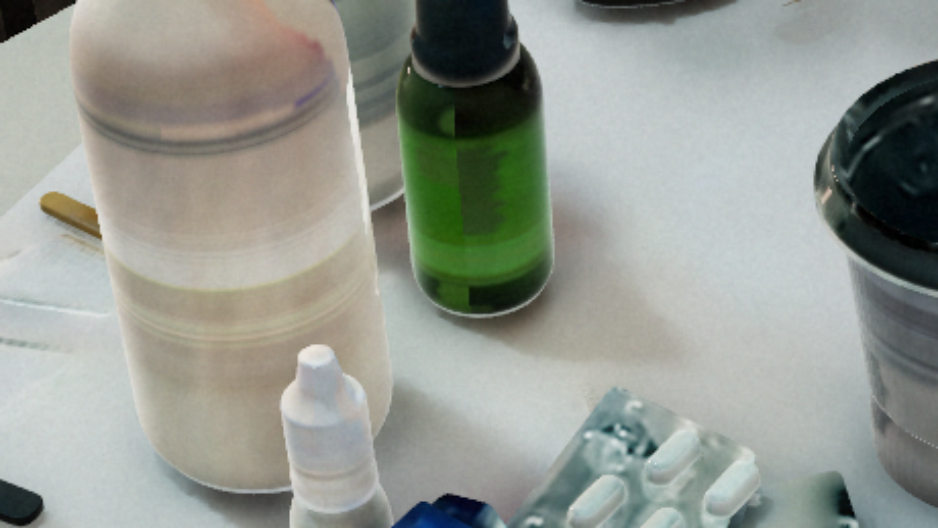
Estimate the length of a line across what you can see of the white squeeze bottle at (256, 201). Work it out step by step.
Actual span ≈ 6.1 cm
Edges: (100, 224), (366, 186)
Span in the image = √((366 - 100)² + (224 - 186)²) = 269 px
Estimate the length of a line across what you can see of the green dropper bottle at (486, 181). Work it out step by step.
Actual span ≈ 3.5 cm
Edges: (404, 189), (548, 176)
Span in the image = √((548 - 404)² + (189 - 176)²) = 145 px
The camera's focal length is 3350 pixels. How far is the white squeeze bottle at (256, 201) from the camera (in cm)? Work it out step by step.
Distance = focal length × actual span / span in the image = 3350 × 6.1 / 269 = 76.0 cm
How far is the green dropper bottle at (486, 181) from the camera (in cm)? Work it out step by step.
Distance = focal length × actual span / span in the image = 3350 × 3.5 / 145 = 80.9 cm
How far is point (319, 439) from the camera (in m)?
0.724
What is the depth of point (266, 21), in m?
0.719
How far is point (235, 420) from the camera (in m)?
0.771
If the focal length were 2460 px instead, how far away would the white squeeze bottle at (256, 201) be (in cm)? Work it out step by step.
Distance = focal length × actual span / span in the image = 2460 × 6.1 / 269 = 55.8 cm
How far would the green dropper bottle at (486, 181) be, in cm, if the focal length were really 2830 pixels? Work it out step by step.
Distance = focal length × actual span / span in the image = 2830 × 3.5 / 145 = 68.3 cm
